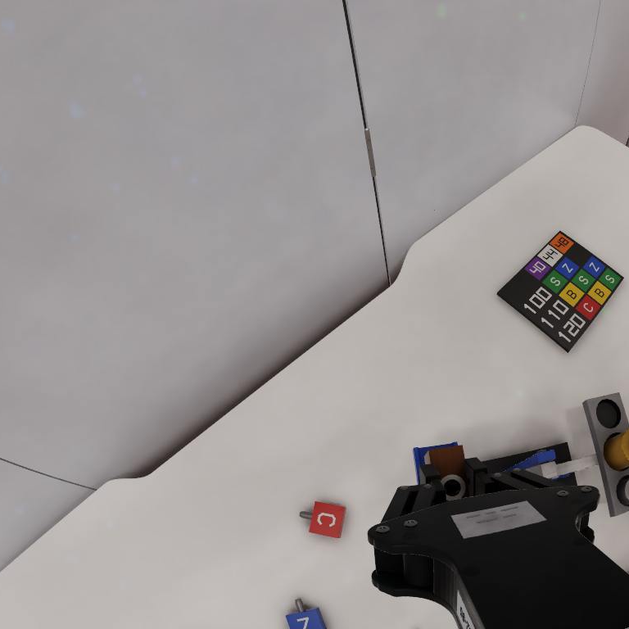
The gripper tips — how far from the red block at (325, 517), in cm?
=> 13.2 cm.
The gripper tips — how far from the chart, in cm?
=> 26.1 cm.
